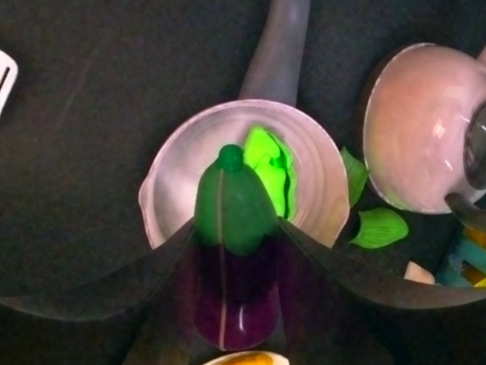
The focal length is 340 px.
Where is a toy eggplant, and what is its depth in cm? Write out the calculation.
Pixel: (250, 315)
Endpoints: (198, 247), (276, 247)
Size in pixels = 276 - 198 = 78 px
Real size ≈ 2.6 cm
Depth = focal length × real size / size in pixels = 340 × 2.6 / 78 = 11.3 cm
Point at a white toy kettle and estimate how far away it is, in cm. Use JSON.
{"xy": [418, 165], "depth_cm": 17.1}
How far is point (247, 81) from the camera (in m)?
0.174
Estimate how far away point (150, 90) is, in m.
0.186
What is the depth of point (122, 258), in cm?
20.1
